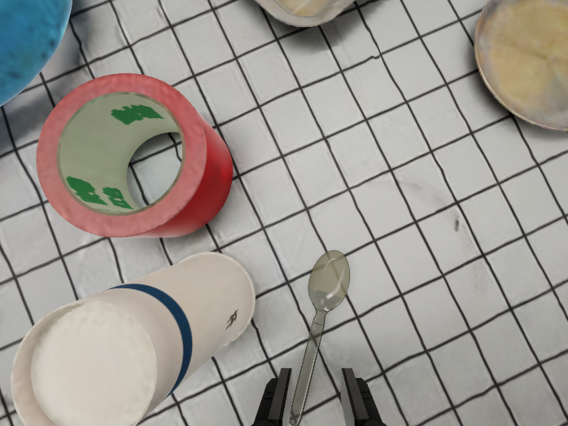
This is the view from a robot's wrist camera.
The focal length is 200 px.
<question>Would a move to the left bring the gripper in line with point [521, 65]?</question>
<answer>No.</answer>
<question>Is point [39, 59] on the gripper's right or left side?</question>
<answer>Left.</answer>
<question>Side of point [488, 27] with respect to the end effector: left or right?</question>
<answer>Right.</answer>
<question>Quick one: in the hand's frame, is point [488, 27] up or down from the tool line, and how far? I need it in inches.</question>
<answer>Up by 10.5in.</answer>
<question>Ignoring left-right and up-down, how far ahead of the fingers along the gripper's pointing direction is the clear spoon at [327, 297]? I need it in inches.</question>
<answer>1.2in.</answer>
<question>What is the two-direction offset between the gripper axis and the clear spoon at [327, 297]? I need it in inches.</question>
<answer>Right by 0.4in, up by 1.8in.</answer>
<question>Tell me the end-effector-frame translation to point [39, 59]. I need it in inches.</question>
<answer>Left by 7.8in, up by 8.6in, forward by 0.5in.</answer>
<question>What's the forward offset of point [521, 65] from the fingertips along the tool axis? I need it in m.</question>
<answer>0.036m.</answer>
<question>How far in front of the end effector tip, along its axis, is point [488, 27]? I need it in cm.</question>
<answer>3.5cm.</answer>
